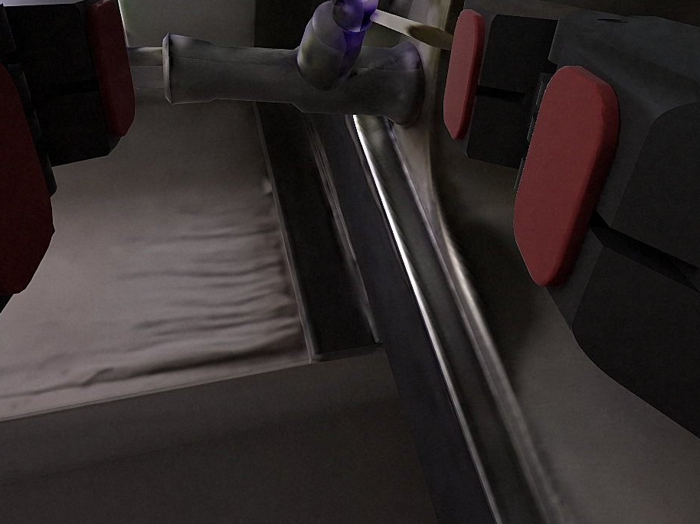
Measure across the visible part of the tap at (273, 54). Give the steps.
Real span ≈ 12.5 cm
Edges: (162, 43), (422, 69)
Apparent span = √((422 - 162)² + (69 - 43)²) = 261 px
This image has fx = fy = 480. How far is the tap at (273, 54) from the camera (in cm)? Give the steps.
Distance = focal length · real span / apparent span = 480 · 12.5 / 261 = 23.0 cm
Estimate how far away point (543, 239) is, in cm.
8.2
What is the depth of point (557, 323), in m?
0.22
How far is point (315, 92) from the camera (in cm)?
23.8
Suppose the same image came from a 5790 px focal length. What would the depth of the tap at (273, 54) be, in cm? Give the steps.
Distance = focal length · real span / apparent span = 5790 · 12.5 / 261 = 277.3 cm
